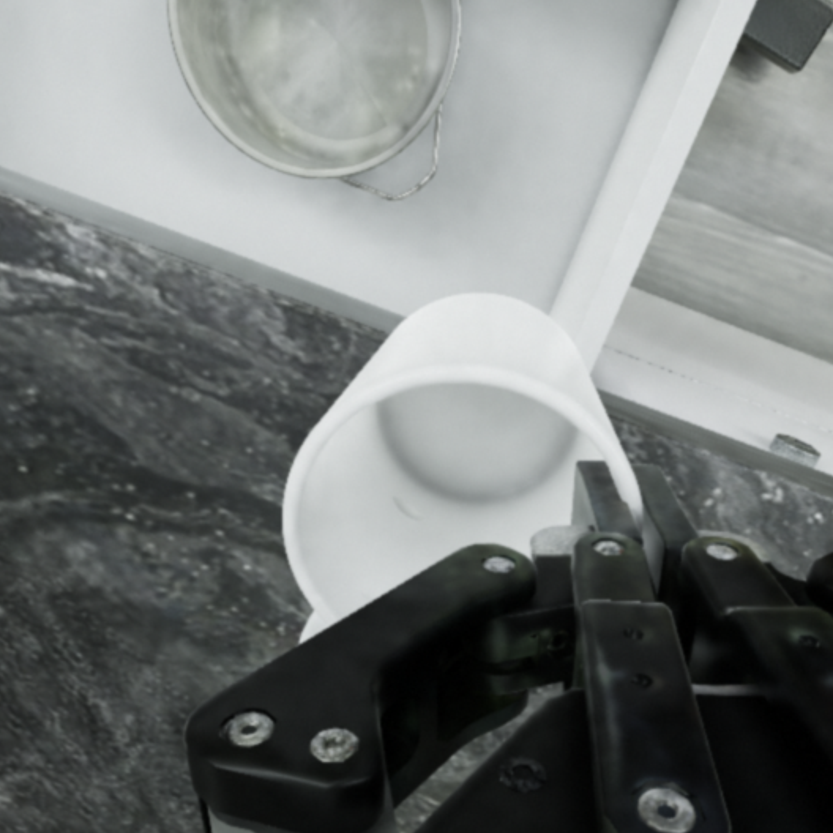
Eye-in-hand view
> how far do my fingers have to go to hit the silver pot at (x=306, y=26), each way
Left by 11.2 centimetres, up by 11.6 centimetres and forward by 26.8 centimetres
